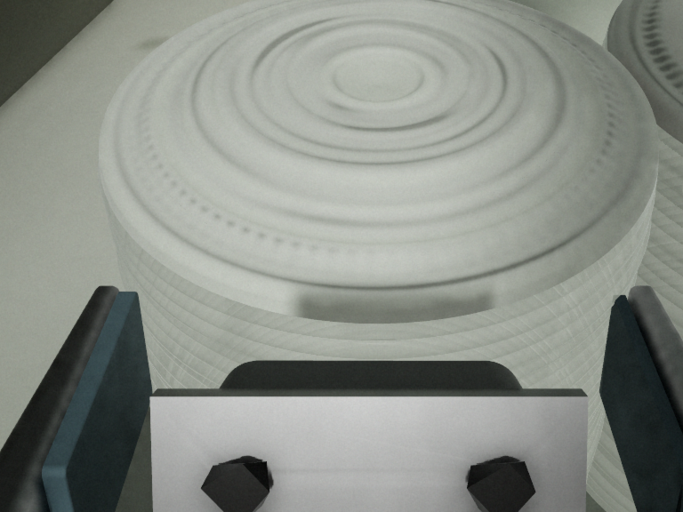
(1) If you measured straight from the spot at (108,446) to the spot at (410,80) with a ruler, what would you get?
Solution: approx. 7.7 centimeters
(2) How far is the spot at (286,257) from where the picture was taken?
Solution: approx. 13.9 centimeters
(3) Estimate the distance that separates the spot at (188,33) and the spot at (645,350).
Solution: approx. 10.5 centimeters
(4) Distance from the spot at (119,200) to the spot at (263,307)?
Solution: approx. 3.2 centimeters
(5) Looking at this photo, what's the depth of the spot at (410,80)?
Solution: approx. 16.4 centimeters
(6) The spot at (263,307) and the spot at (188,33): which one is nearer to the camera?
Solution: the spot at (263,307)
